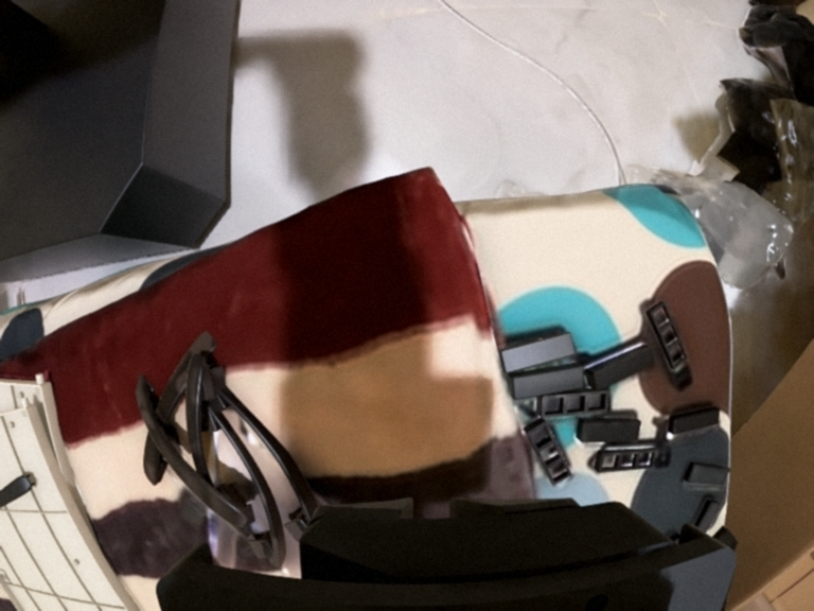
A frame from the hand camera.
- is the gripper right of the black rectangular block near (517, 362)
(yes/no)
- no
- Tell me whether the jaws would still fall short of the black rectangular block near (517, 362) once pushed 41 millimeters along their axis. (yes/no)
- yes
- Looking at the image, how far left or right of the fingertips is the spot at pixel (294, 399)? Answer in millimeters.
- left 67 millimeters
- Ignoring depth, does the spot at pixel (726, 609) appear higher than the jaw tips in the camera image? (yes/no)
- no
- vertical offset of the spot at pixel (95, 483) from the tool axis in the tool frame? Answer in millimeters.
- down 44 millimeters
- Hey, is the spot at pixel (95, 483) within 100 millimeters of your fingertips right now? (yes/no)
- no
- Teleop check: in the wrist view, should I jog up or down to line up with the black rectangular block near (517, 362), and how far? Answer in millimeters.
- up 55 millimeters
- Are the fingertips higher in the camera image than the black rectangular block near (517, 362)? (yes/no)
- no
